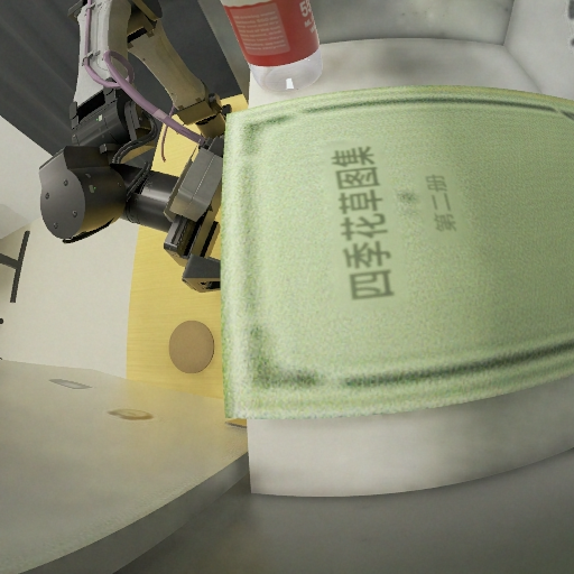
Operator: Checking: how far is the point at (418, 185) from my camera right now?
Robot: about 12.2 cm
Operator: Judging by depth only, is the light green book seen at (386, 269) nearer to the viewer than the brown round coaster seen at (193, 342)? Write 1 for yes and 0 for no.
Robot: 1
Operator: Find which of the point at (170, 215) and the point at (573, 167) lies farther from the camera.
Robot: the point at (170, 215)
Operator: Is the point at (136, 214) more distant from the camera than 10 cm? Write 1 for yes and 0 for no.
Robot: 1
